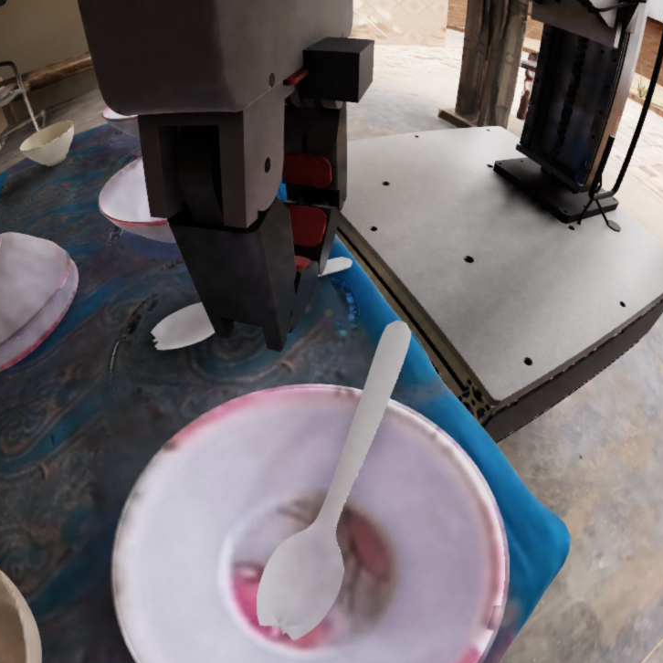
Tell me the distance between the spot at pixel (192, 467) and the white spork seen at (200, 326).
Around 12.3 cm, point to point.
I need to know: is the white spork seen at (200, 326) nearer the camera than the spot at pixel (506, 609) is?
no
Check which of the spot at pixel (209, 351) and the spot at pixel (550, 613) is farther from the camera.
The spot at pixel (550, 613), I'd say.
